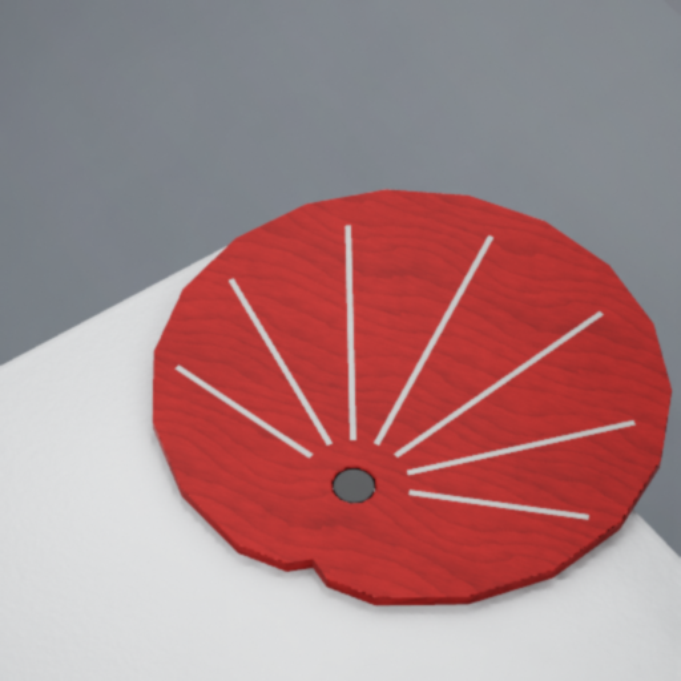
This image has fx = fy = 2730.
- Find the true width of the red disc near column 470, row 446. I need it in cm. Roughly is fine.
= 17
- Depth reading at the red disc near column 470, row 446? I need it in cm. Roughly is fine.
= 89
